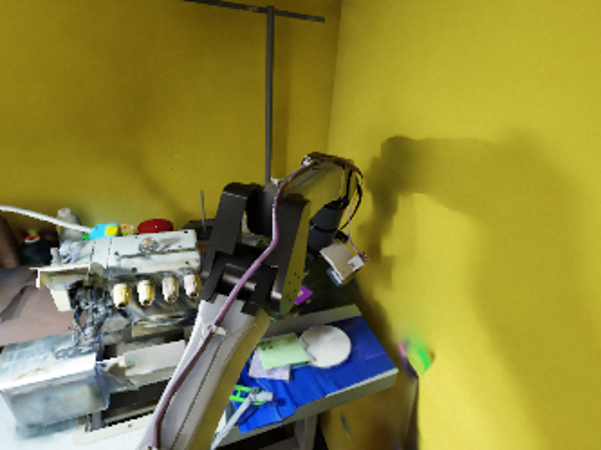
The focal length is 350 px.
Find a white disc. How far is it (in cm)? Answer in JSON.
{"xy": [325, 342], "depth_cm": 66.7}
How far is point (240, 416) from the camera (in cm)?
53.1
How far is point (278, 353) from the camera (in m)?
0.62
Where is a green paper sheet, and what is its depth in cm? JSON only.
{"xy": [282, 347], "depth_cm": 63.4}
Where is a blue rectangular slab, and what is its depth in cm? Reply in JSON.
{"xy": [298, 389], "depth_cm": 58.1}
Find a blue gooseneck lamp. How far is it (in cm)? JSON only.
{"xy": [98, 230], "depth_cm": 55.8}
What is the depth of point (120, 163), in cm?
76.3
